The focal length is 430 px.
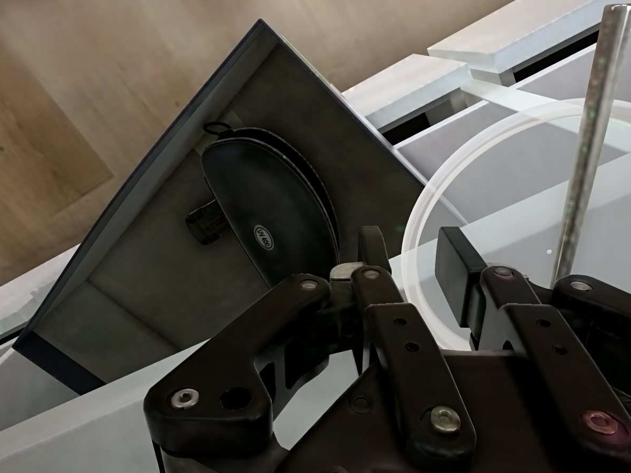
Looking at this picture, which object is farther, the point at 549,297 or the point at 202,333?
the point at 202,333

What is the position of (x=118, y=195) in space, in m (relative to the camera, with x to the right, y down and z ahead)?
(-0.130, -0.027, 0.281)

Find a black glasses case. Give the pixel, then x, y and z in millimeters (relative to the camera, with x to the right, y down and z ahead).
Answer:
(259,183), at (-40, -38, 305)

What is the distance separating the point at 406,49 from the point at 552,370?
713 mm

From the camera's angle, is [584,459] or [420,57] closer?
[584,459]

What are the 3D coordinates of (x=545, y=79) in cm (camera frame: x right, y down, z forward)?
(18.6, -12.7, 34.6)

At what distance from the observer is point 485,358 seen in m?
0.09

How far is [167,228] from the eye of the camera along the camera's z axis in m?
0.41

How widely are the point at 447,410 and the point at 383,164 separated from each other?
32.1 centimetres

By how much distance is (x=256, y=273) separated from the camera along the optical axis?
0.42m

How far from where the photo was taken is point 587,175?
0.14m

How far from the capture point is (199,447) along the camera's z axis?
0.08 m

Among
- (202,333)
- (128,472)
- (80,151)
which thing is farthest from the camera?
(80,151)

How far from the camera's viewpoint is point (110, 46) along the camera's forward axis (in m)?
0.71

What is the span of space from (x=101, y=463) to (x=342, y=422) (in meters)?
0.22

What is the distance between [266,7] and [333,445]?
0.74m

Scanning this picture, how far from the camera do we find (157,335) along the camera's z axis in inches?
17.66

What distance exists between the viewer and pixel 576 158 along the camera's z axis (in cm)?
14.4
